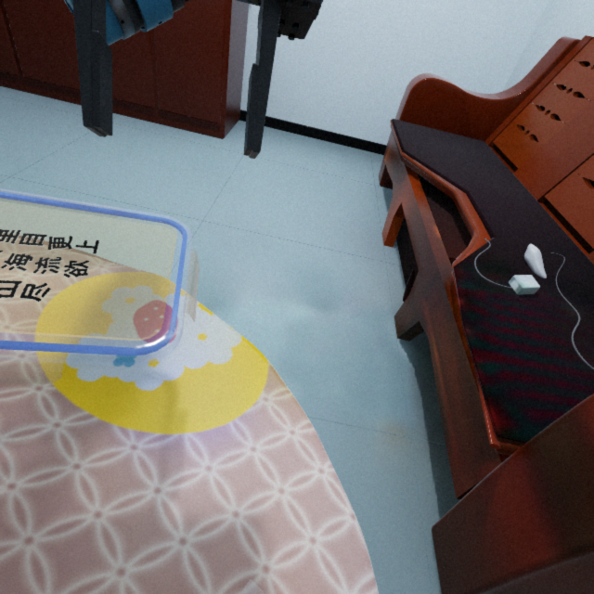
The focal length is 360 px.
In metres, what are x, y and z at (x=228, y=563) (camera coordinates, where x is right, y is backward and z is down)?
(-0.045, -0.235, 0.176)

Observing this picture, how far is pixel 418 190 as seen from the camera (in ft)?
4.55

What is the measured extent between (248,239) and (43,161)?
3.367 ft

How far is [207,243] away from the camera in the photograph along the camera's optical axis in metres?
1.39

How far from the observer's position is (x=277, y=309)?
3.928ft

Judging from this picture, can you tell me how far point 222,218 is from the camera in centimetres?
154.4

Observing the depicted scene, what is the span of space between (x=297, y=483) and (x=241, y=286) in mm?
1004

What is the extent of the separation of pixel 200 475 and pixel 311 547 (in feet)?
0.31

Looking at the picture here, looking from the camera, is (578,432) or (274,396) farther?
(578,432)

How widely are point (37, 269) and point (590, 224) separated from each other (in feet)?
4.77

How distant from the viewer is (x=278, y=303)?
1219mm

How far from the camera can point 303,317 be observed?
1.19 m

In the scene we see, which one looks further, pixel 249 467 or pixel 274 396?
pixel 274 396

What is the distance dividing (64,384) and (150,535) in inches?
5.75

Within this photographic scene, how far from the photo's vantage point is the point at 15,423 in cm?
27.2

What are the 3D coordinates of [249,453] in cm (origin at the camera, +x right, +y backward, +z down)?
(-3.9, -29.0, 12.7)

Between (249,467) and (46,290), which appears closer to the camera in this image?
(46,290)

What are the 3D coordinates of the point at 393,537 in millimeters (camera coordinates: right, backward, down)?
(206, -757, 511)

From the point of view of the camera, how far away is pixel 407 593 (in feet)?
2.27

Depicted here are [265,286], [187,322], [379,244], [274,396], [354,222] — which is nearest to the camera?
[274,396]

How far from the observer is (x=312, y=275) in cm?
137.3

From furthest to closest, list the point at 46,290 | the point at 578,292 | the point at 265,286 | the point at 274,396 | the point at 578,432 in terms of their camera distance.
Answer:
the point at 265,286, the point at 578,292, the point at 578,432, the point at 274,396, the point at 46,290

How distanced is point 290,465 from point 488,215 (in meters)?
1.16
